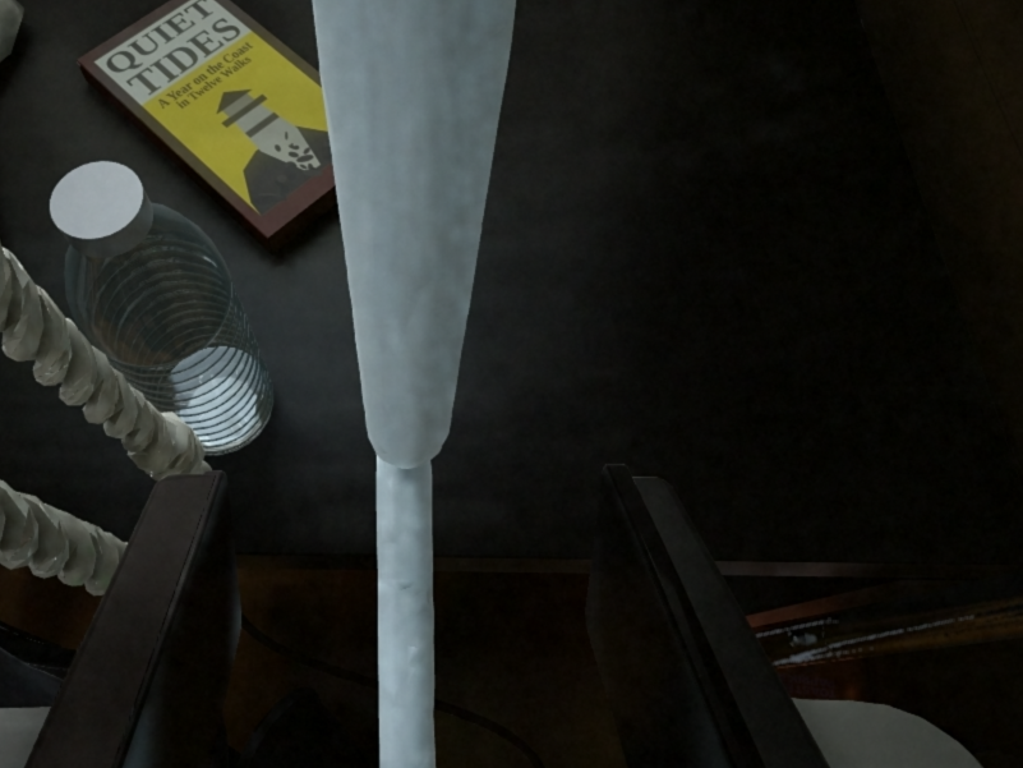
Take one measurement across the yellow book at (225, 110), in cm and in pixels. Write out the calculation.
Physical size ≈ 10.8 cm
Edges: (176, 164), (287, 46)
Apparent size = √((287 − 176)² + (164 − 46)²) = 162 px
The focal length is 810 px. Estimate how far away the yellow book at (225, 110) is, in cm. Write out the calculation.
Distance = focal length × physical size ÷ apparent size = 810 × 10.8 ÷ 162 = 54.0 cm
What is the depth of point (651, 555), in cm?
6.8
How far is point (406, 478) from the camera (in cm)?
9.7
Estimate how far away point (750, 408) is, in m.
0.438
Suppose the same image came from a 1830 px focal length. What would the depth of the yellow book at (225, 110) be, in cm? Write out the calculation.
Distance = focal length × physical size ÷ apparent size = 1830 × 10.8 ÷ 162 = 122.0 cm
